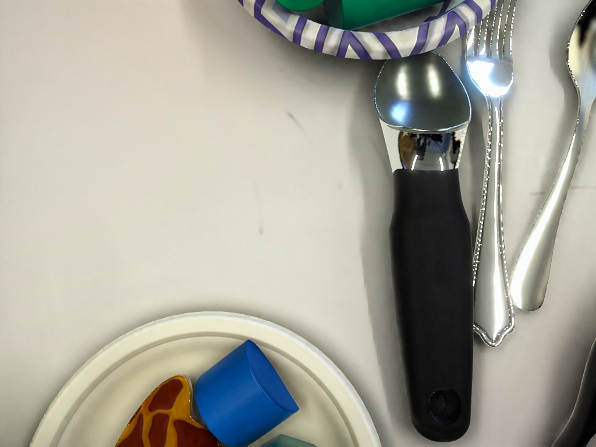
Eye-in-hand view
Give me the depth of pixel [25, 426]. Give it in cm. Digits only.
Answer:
22.1
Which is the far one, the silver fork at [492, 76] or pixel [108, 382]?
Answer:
silver fork at [492, 76]
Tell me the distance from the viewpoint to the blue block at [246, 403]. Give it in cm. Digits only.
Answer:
20.0
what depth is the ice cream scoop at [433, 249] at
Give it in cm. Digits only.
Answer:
21.5
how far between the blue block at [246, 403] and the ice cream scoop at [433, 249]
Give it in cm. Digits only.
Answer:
9.9
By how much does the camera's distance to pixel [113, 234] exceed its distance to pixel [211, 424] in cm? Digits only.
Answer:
3.8
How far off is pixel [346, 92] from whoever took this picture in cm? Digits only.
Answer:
26.0
